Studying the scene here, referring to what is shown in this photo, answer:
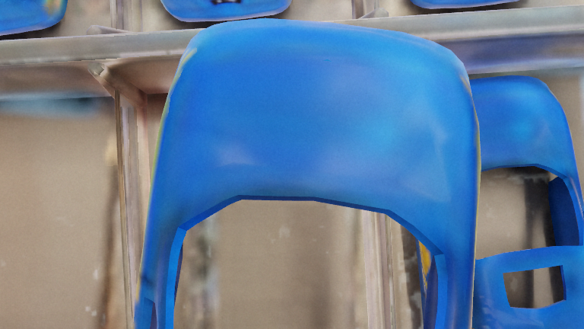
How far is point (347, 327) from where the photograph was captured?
0.645ft

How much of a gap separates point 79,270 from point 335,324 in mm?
89

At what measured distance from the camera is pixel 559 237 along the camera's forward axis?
19.3cm

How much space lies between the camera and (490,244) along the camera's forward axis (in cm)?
19.6

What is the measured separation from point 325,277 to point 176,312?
52 mm

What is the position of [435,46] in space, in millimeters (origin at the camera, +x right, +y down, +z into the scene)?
(23, -19, 94)

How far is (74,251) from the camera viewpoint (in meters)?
0.198

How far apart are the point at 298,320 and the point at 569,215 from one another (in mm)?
94

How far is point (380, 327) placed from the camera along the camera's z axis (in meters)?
0.192

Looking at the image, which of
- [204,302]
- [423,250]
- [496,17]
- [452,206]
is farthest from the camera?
[204,302]

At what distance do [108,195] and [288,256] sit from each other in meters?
0.065

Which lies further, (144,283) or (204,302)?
(204,302)

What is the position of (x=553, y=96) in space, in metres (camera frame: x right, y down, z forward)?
(0.081, -0.021, 0.178)

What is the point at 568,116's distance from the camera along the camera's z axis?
19.6 cm

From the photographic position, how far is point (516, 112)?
0.576 feet

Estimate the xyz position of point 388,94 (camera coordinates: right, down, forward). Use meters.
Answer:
(0.014, -0.010, 0.085)

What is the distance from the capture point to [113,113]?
19.8cm

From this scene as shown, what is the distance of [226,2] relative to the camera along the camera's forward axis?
0.594 ft

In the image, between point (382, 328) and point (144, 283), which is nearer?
point (144, 283)

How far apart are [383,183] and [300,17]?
0.412 ft

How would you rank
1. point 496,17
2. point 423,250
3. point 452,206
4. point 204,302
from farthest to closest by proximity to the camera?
point 204,302 → point 423,250 → point 496,17 → point 452,206

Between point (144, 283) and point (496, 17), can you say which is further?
point (496, 17)
